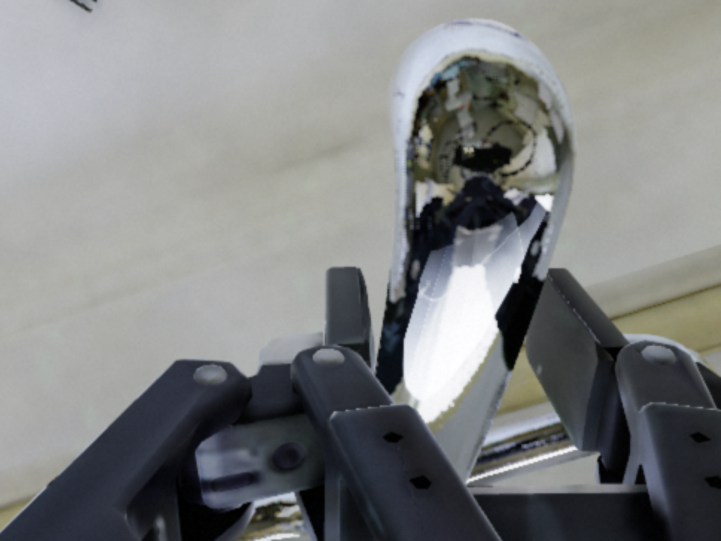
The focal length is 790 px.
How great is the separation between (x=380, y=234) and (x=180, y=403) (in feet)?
1.184

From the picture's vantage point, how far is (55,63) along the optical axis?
0.465 meters

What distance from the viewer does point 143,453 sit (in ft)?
0.327

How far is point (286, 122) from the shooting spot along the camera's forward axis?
0.496 meters

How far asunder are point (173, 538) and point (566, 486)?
2.06 inches

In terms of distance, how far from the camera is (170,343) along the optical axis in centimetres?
46.1

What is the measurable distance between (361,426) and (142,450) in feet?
0.094

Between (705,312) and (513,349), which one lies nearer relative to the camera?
(513,349)

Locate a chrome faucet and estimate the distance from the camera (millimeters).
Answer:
(461, 139), 115 millimeters

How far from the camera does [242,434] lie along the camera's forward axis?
4.61 inches

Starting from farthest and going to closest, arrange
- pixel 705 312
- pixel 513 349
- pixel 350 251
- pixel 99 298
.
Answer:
1. pixel 99 298
2. pixel 350 251
3. pixel 705 312
4. pixel 513 349

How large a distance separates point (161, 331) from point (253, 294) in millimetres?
60

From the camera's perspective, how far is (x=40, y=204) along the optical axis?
50.4 centimetres

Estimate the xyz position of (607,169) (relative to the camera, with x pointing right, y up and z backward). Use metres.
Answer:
(0.138, 0.057, -0.453)

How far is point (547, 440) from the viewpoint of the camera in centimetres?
24.0

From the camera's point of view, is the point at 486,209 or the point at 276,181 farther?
the point at 276,181

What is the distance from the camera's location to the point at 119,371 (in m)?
0.458

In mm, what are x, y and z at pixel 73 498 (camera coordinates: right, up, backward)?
(-34, -27, -91)
